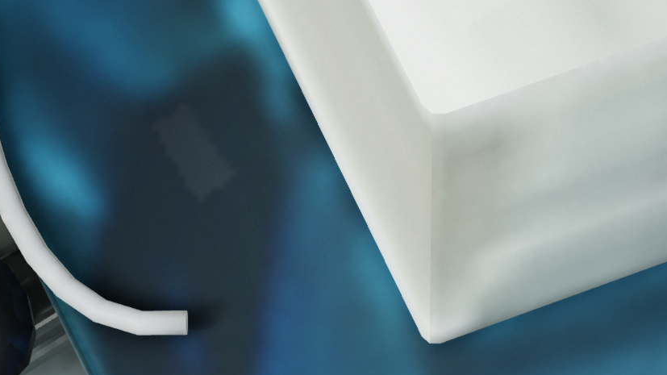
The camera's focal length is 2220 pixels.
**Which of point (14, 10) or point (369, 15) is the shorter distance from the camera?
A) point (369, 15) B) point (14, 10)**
A

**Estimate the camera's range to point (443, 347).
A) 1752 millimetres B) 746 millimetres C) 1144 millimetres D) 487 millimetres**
D

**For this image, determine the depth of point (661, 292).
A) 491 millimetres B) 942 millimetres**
A

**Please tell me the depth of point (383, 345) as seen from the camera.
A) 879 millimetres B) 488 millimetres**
B

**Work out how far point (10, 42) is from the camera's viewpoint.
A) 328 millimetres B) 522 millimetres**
B

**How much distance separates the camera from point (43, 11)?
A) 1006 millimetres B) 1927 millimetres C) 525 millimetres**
C

